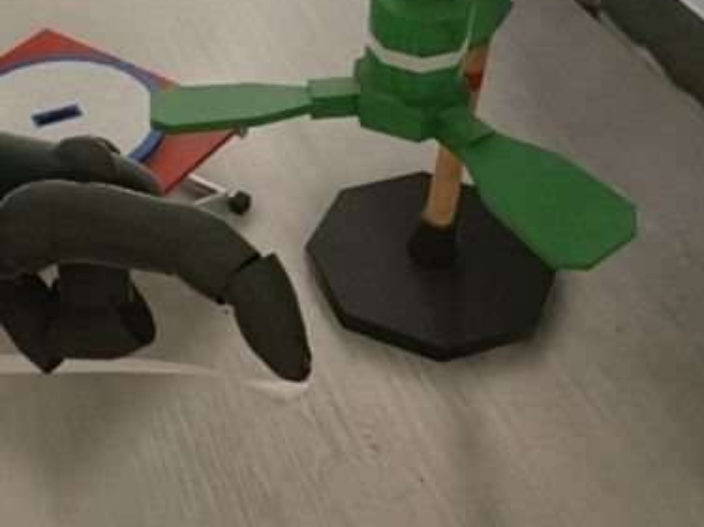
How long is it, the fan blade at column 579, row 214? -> approx. 8.3 cm
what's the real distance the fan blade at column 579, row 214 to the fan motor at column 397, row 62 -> approx. 8.6 cm
